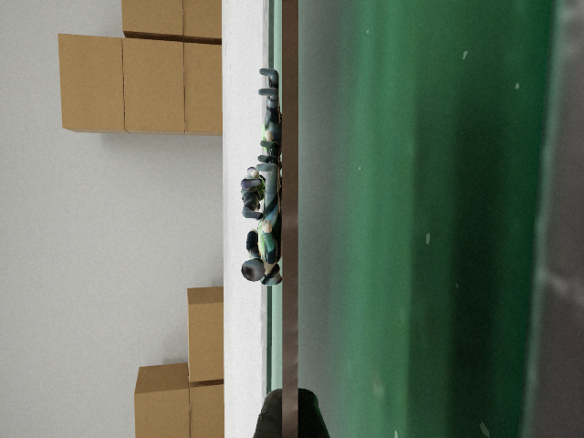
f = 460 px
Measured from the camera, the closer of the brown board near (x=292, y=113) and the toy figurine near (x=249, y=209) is the brown board.
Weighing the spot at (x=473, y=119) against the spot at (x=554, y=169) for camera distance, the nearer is the spot at (x=554, y=169).
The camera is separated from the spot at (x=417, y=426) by 17.4 cm.
